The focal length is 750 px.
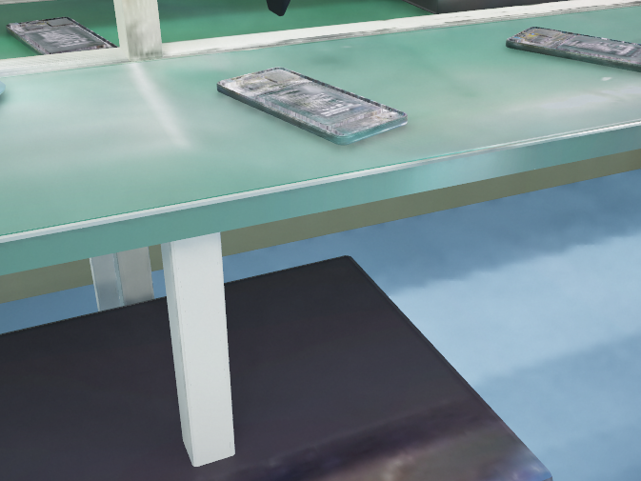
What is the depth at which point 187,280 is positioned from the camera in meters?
0.522

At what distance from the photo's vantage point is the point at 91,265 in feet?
4.024

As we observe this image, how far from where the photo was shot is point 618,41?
0.786 meters

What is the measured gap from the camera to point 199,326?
1.786ft

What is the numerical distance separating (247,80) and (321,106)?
9.5 cm

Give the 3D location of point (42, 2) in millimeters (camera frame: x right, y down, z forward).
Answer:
(-367, -314, 998)

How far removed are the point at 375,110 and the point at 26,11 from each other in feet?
1.885

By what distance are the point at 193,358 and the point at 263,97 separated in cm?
22.0

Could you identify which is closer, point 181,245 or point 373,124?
point 181,245

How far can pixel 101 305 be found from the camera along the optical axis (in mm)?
1264

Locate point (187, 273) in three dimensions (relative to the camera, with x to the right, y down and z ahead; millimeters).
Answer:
(-92, 23, 519)

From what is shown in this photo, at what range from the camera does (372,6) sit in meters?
0.996

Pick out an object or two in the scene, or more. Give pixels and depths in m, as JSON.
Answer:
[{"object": "disassembled phone", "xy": [568, 40], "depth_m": 0.789}]

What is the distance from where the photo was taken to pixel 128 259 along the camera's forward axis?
84.3 cm

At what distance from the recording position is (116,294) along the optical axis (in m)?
1.267

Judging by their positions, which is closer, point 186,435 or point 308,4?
point 186,435

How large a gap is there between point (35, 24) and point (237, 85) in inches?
14.00

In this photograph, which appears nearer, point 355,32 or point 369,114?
point 369,114
